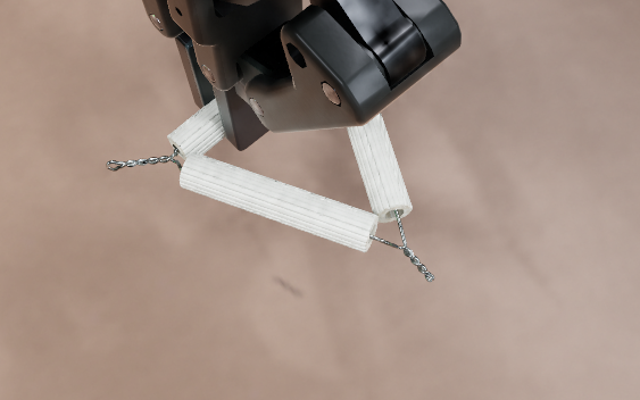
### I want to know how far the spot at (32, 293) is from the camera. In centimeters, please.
30.6 centimeters.

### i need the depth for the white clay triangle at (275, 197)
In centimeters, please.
25.5 centimeters.

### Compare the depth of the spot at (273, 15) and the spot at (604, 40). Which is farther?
The spot at (604, 40).

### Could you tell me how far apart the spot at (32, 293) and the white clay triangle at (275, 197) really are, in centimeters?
10.1 centimeters.

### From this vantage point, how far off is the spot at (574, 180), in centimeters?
31.6 centimeters.

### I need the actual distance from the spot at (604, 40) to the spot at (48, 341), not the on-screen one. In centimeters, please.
21.5 centimeters.

